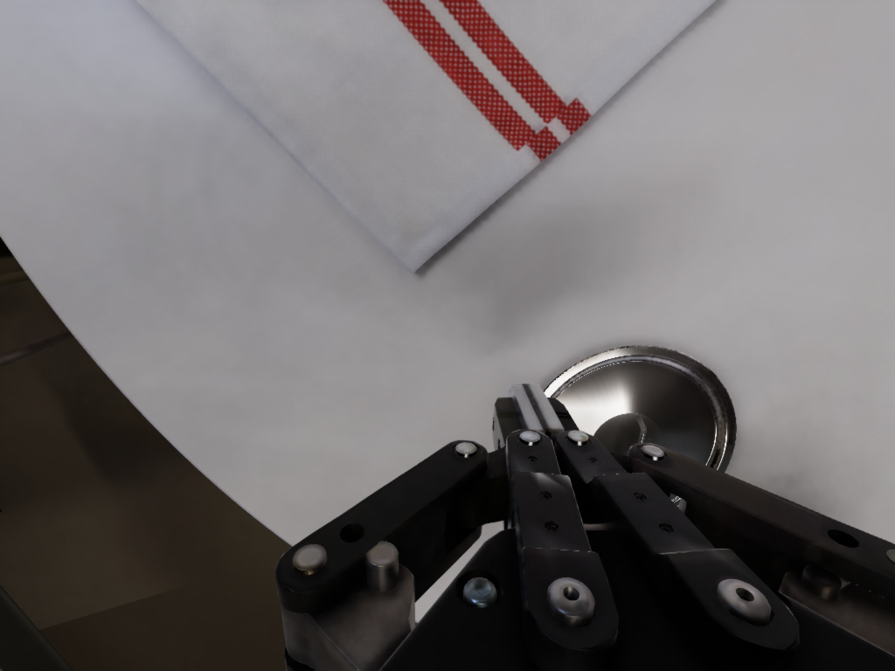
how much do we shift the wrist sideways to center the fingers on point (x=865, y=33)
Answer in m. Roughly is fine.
right by 0.12
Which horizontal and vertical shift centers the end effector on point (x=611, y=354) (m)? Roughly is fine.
right by 0.04, then up by 0.01
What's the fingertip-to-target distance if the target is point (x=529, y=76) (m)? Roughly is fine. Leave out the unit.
0.12
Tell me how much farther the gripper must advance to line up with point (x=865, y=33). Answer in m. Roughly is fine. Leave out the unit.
0.03
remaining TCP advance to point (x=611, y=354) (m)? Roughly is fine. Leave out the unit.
0.03
